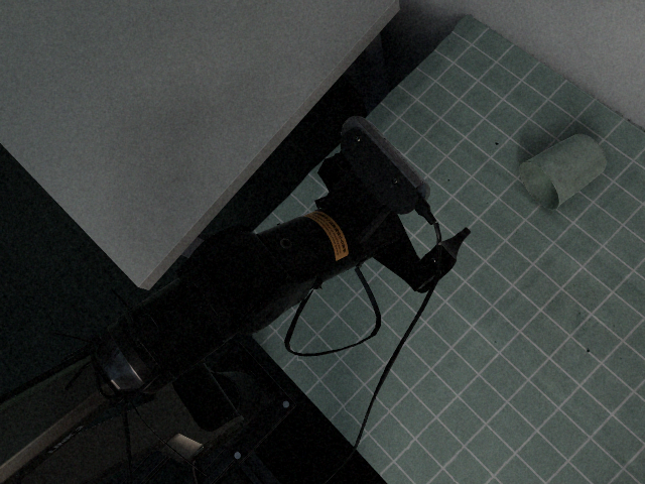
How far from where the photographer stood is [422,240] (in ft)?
2.431

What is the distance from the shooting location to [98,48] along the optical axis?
0.912 meters

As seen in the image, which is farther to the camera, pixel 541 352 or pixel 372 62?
pixel 372 62

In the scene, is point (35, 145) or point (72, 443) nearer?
point (72, 443)

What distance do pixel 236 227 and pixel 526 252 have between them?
18.58 inches

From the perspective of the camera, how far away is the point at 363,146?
40.1cm

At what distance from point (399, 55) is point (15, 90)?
2.446 feet

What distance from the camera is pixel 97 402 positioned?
1.098 ft

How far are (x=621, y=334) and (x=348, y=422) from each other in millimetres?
367

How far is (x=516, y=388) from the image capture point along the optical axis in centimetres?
67.3

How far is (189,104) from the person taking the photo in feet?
2.781

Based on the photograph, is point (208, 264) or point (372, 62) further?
point (372, 62)

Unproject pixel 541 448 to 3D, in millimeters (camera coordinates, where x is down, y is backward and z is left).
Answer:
(255, -652, -271)

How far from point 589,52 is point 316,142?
102.3 centimetres

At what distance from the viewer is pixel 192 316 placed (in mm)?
344

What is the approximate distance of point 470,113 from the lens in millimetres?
771

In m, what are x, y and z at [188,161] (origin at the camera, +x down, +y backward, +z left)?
(-0.125, -0.823, 0.209)

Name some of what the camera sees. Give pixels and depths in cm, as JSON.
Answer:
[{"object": "light green cup", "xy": [539, 172], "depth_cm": 72.1}]
